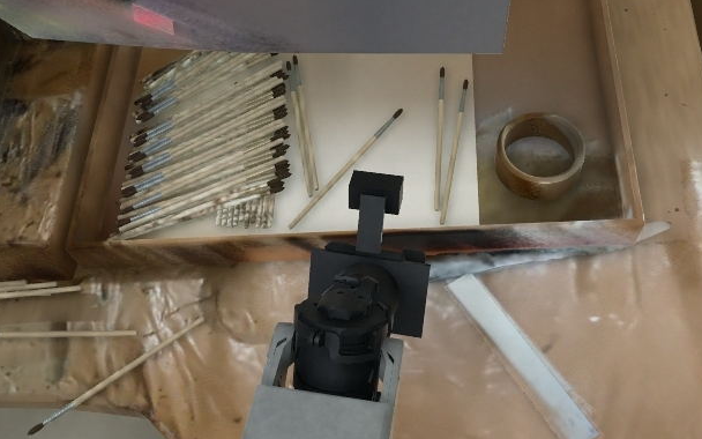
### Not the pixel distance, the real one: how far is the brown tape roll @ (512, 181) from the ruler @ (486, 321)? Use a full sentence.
The real-world distance between the brown tape roll @ (512, 181) and the ruler @ (486, 321) is approximately 16.0 cm.

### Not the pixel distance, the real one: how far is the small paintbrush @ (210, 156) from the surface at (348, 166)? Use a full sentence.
The real-world distance between the small paintbrush @ (210, 156) and the surface at (348, 166) is approximately 15.9 cm.

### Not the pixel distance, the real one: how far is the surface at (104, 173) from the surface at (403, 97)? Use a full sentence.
The real-world distance between the surface at (104, 173) and the surface at (403, 97) is approximately 36.4 cm.

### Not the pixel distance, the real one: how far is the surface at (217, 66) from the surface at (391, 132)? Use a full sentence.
The real-world distance between the surface at (217, 66) and the surface at (391, 132) is approximately 24.6 cm.

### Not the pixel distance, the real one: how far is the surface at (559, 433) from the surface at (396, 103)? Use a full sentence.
The real-world distance between the surface at (559, 433) and the surface at (396, 103) is approximately 42.2 cm.

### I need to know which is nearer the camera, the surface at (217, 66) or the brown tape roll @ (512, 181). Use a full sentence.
When the surface at (217, 66) and the brown tape roll @ (512, 181) are compared by distance to the camera, the closer is the brown tape roll @ (512, 181).

